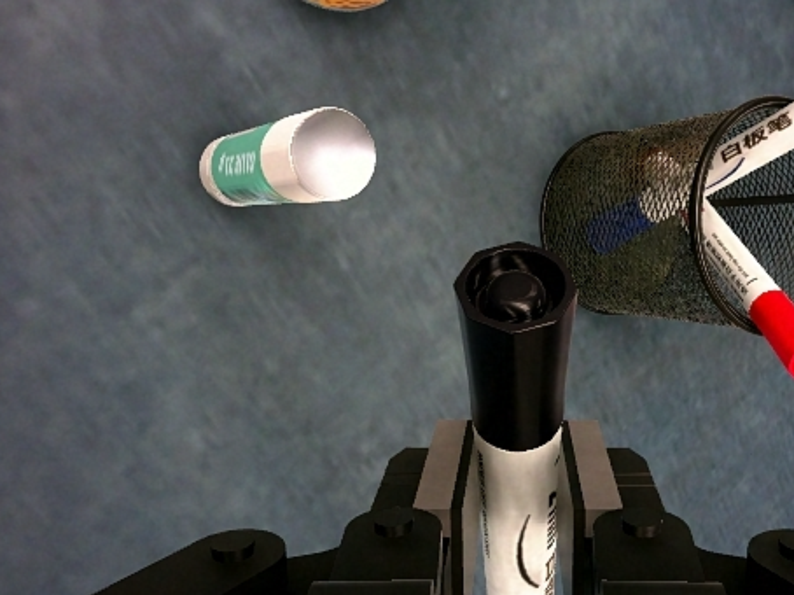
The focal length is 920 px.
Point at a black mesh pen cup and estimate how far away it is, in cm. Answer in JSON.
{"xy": [558, 226], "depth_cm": 38.7}
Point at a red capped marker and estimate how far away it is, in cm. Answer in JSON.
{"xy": [733, 268], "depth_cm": 34.4}
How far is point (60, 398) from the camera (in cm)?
29.7
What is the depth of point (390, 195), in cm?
35.8
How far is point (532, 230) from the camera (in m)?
0.40
